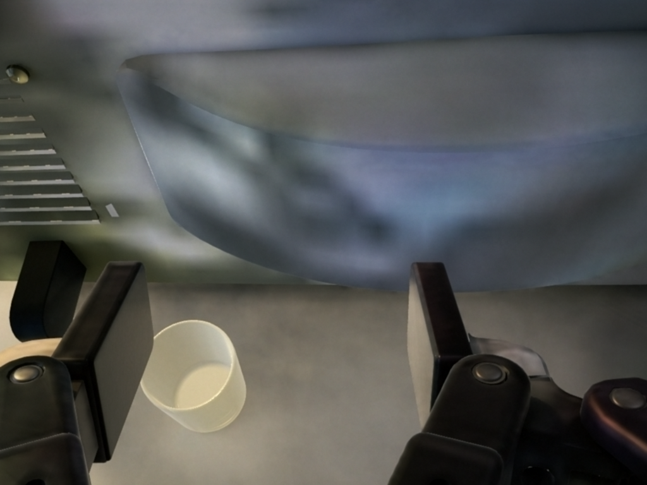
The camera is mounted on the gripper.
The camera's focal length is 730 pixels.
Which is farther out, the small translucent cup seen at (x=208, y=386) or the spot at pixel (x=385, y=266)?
small translucent cup seen at (x=208, y=386)
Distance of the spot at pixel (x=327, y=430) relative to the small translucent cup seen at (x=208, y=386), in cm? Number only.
5.7
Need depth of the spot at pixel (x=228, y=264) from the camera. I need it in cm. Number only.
31.2
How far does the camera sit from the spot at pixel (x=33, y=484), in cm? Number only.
8.5
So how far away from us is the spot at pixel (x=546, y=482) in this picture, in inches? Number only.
4.3
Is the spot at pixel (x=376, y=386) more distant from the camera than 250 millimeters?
Yes.
